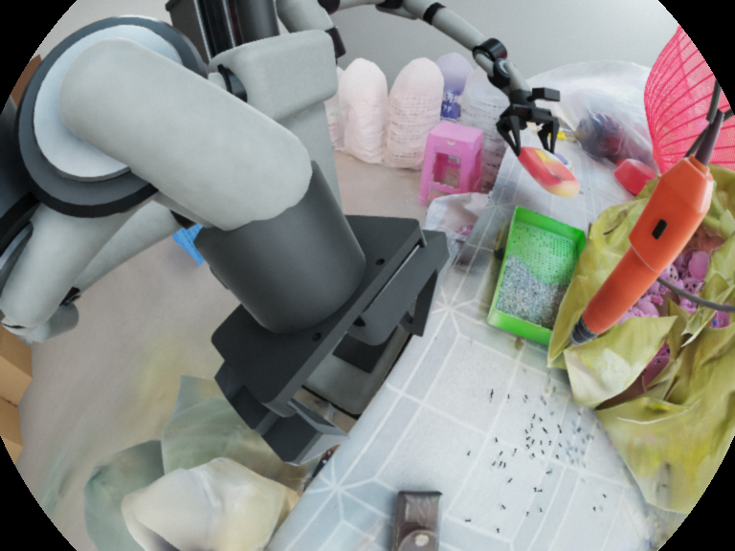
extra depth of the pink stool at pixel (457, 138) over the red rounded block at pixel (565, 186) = 0.934 metres
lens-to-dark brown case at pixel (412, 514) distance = 0.194 metres
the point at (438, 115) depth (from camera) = 1.640 metres
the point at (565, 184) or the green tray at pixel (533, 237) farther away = the green tray at pixel (533, 237)
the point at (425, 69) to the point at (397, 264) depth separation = 1.242 metres
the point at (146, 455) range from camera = 0.497 metres
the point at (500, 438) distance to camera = 0.257 metres
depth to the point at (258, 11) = 0.238 metres
